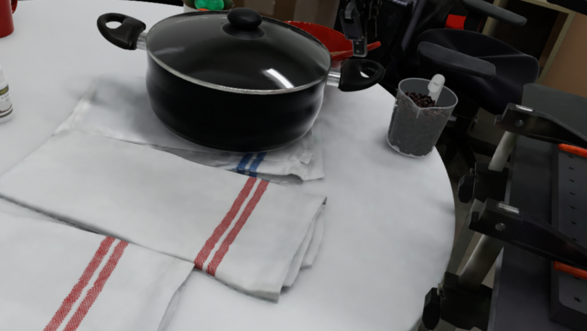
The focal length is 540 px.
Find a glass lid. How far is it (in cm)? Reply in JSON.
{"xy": [267, 47], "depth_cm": 67.2}
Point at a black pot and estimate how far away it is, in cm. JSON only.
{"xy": [267, 128], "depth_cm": 65.1}
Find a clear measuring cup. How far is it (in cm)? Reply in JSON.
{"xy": [418, 141], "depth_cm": 73.3}
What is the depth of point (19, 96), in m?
0.74
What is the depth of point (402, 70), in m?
1.73
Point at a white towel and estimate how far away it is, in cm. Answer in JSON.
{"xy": [7, 270], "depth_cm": 48.9}
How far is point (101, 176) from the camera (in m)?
0.61
